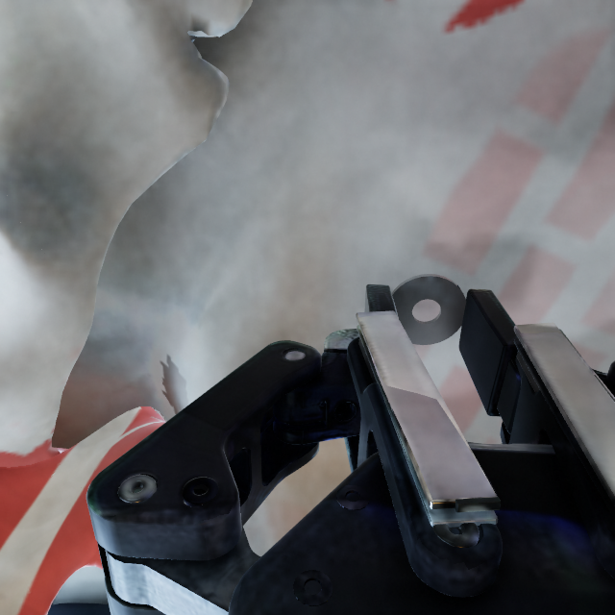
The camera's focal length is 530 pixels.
Please report the distance between the lens and the washer located at (x=454, y=307). Use cm. -> Looks like 16.6 cm.
What's the camera's distance to point (x=126, y=366) in cm? -> Depth: 22.3 cm.
Pick the nearer of point (x=18, y=494) and point (x=323, y=409). -> That's point (x=323, y=409).
What is the depth value of point (x=304, y=28) in cm? -> 15.5 cm from the camera.
camera to point (x=292, y=534) distance pls
Use cm. -> It's about 7.8 cm away.
How much is the distance from point (x=18, y=494) to the washer located at (x=454, y=307) in cm? -> Around 15.8 cm.
What's the depth to point (x=281, y=552) in cm? -> About 7.5 cm.
How far does the camera sit from point (x=288, y=466) in cm? -> Estimated at 12.1 cm.
